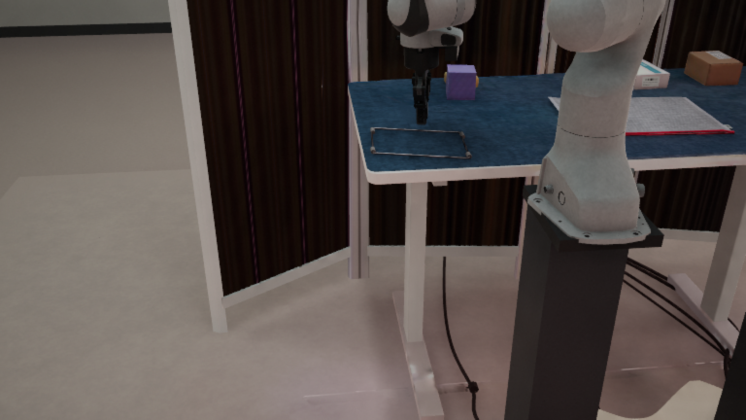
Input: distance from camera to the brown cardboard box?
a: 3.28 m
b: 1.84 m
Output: b
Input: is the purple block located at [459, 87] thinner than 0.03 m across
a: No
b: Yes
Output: a
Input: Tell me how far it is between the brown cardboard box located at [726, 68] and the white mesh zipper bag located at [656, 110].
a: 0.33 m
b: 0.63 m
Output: a
